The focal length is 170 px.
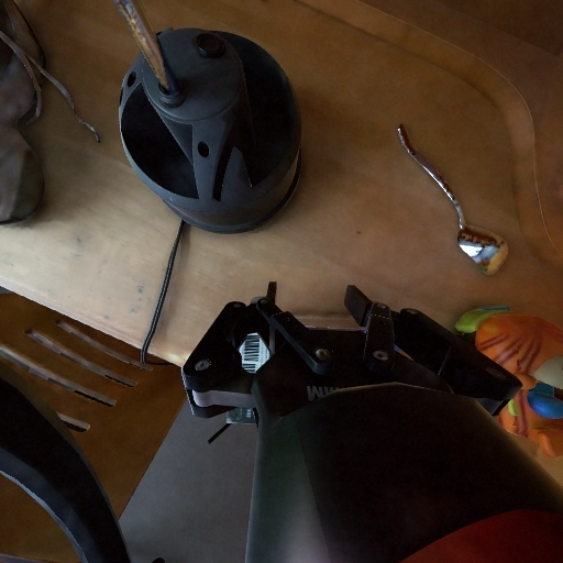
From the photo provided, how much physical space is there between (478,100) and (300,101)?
220 mm

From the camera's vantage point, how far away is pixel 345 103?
0.210m

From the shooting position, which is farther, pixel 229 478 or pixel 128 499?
pixel 229 478

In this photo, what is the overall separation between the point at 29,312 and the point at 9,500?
29.2cm

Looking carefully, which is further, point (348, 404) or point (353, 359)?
point (353, 359)

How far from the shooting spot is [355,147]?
0.684 feet

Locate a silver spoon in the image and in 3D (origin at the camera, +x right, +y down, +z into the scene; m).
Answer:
(472, 236), at (0.217, -0.051, 0.197)

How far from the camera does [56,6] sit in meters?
0.206

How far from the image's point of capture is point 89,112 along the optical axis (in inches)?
8.01

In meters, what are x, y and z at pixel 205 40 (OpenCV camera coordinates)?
(-0.052, -0.163, 0.117)

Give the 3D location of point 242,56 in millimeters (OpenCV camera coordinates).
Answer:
(-37, -213, 164)

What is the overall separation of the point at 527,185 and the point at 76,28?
1.838 ft

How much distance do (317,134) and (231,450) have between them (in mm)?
1301

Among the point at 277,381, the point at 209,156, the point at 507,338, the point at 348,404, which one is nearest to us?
the point at 348,404

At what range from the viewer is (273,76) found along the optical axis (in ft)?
0.536

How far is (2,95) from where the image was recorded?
0.576 feet

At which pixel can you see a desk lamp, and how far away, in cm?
(200, 140), 12.3 cm

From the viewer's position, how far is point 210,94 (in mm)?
117

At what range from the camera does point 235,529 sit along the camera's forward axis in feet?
2.925
